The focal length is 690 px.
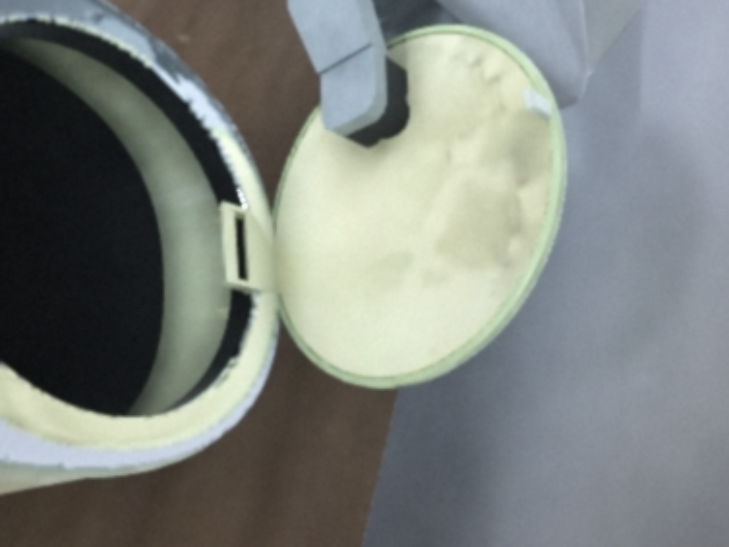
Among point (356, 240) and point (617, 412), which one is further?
point (617, 412)

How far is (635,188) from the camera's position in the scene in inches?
11.06

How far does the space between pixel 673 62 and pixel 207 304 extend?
208mm

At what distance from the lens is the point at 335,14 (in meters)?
0.172

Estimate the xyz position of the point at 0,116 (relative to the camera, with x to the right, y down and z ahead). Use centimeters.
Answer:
(-11.0, -4.7, 19.9)

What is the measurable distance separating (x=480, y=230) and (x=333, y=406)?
0.418 feet

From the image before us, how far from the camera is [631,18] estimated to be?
1.130 feet

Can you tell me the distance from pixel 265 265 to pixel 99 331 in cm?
5.4

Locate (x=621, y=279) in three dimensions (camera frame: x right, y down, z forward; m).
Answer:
(0.095, 0.002, 0.268)

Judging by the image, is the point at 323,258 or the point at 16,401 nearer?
the point at 16,401

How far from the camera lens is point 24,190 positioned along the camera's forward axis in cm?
21.3

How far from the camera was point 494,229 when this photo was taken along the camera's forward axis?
15.2 centimetres

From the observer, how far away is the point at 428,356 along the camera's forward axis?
157mm

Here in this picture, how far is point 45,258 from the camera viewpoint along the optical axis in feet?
0.699

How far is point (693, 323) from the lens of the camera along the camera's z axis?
0.704ft

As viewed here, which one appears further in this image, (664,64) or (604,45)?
(604,45)
